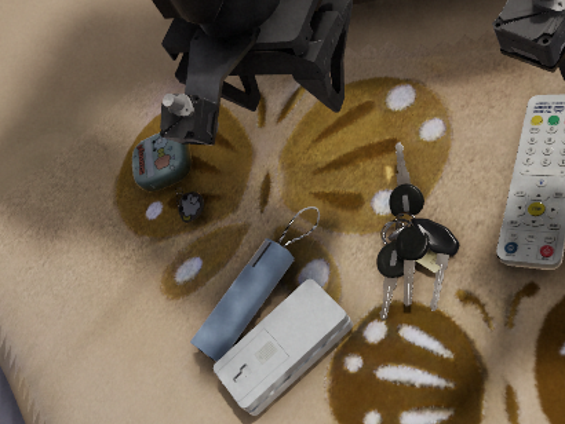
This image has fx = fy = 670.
Q1. What's the range from the camera to the surface at x=324, y=242?
A1. 0.584 meters.

Q2. Does the surface at x=219, y=269 or the white tv remote at x=543, y=227 sit farther from the camera?
A2. The surface at x=219, y=269.

Q3. Which would the camera see as farther away: the surface at x=529, y=58 or the black-headed keys at x=412, y=248?
A3. The black-headed keys at x=412, y=248.

Q4. How far into the scene is the surface at x=31, y=98, counting from the camera?
A4. 0.830 meters.

Q5. How much larger is the depth of the surface at x=123, y=296 than that of the surface at x=550, y=339?
A5. 0.148 meters.

Q6. What distance is there between the black-headed keys at x=412, y=248 and the white rectangular block at x=266, y=354?
A6. 0.142 meters.

Q7. Has the white rectangular block at x=266, y=354 got more than 1 meter of space between it and the camera? True or false?
A7. False.

